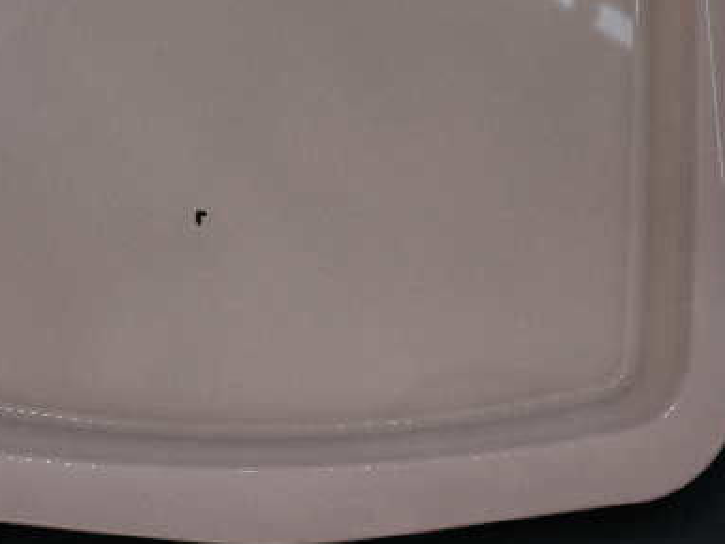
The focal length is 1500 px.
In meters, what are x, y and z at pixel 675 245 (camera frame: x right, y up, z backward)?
(0.051, 0.004, -0.246)

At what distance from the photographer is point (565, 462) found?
0.238m

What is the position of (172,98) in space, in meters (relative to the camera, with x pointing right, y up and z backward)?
(-0.033, 0.030, -0.261)

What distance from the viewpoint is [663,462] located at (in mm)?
238

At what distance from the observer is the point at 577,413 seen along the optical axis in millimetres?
246

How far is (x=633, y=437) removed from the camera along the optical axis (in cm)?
23.8

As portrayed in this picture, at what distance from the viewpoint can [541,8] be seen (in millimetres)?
261

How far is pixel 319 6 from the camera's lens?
26.2 cm

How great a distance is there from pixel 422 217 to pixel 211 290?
3.8cm

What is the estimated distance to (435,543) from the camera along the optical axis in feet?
0.819

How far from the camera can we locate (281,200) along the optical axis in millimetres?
257

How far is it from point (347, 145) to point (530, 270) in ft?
0.124

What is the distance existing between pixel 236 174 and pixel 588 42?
0.211 feet

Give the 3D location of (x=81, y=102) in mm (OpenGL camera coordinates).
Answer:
(-48, 29, -262)

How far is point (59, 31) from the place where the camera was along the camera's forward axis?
0.264 meters

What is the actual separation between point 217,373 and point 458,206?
50 millimetres
